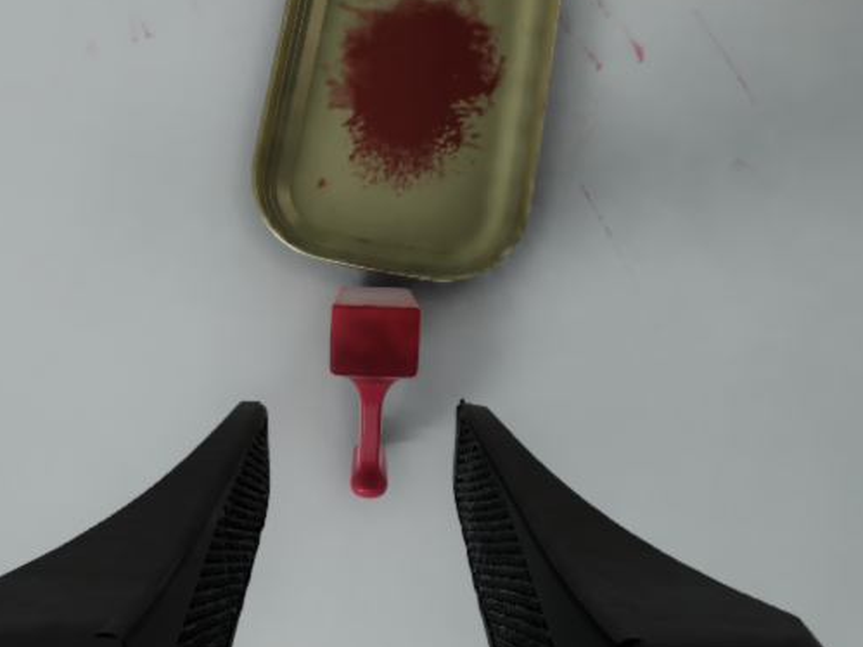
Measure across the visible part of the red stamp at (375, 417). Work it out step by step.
True size ≈ 5.5 cm
Edge pixels: (375, 287), (375, 498)
Apparent size = 498 − 287 = 211 px
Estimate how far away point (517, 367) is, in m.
0.176
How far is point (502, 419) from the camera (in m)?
0.174
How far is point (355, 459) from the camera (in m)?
0.156
